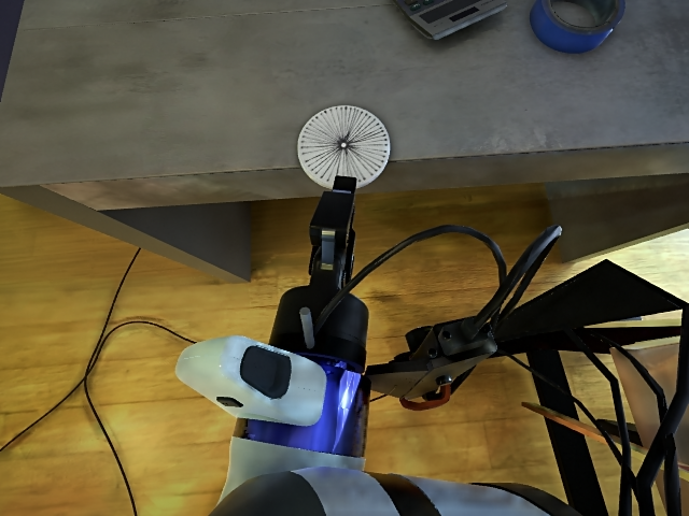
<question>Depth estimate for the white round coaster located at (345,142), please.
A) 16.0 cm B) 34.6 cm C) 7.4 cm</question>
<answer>B</answer>
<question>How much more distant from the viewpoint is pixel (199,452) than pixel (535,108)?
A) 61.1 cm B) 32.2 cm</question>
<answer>A</answer>
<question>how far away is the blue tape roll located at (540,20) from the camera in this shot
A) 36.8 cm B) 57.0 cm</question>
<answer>A</answer>
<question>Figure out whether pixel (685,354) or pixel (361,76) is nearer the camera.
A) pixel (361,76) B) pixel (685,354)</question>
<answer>B</answer>
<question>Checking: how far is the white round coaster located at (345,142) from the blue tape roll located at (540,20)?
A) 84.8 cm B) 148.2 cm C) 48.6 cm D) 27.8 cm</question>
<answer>D</answer>
